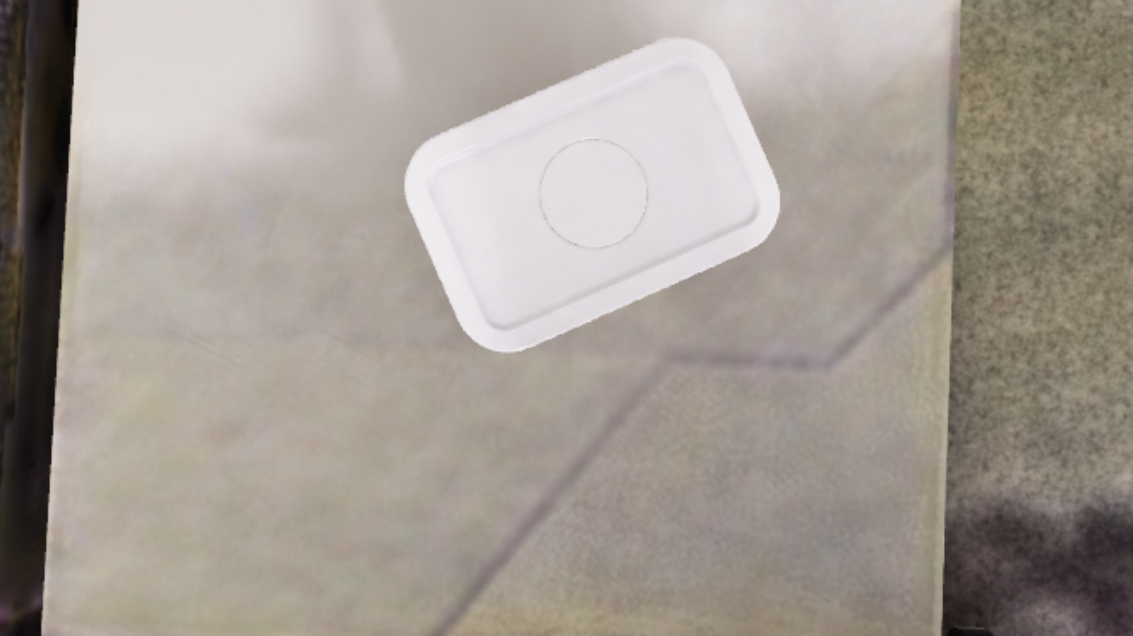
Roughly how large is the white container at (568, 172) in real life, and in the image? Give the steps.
Actual span ≈ 15.8 cm
Edge pixels: (433, 263), (750, 124)
Span in the image = √((750 - 433)² + (263 - 124)²) = 346 px
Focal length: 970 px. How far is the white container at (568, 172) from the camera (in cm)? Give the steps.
Depth = focal length × actual span / span in the image = 970 × 15.8 / 346 = 44.3 cm
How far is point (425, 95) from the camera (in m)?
0.60
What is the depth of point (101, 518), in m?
0.59
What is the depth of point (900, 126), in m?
0.62
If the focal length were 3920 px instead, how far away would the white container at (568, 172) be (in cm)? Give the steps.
Depth = focal length × actual span / span in the image = 3920 × 15.8 / 346 = 179.0 cm
